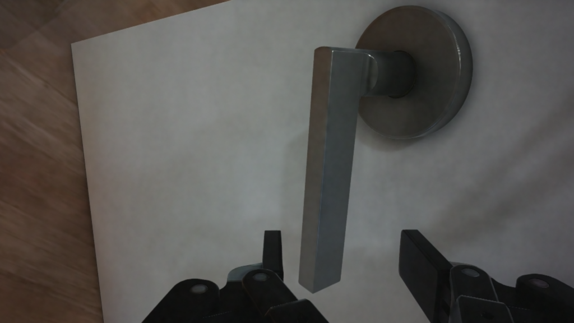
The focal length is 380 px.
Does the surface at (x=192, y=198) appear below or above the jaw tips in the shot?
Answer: above
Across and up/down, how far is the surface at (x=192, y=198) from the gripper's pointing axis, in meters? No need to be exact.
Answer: left by 0.12, down by 0.06
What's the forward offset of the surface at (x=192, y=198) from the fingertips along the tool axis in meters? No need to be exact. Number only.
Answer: 0.27
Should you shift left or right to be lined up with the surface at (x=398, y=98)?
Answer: right
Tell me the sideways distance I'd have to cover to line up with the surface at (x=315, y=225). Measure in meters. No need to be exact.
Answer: left by 0.01
